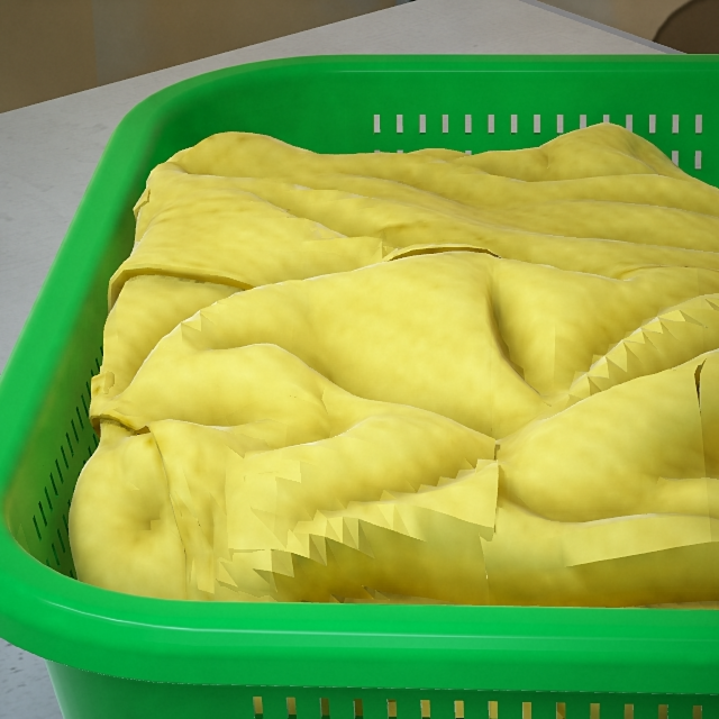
nearest pick (the spot at (37,281), the spot at (117,53)) = spot at (37,281)
lens-to-spot at (409,339) distance (inches) = 29.2
estimated depth of the spot at (453,667) (inches) = 24.2
the spot at (402,464) distance from the spot at (117,53) (inches) = 26.0
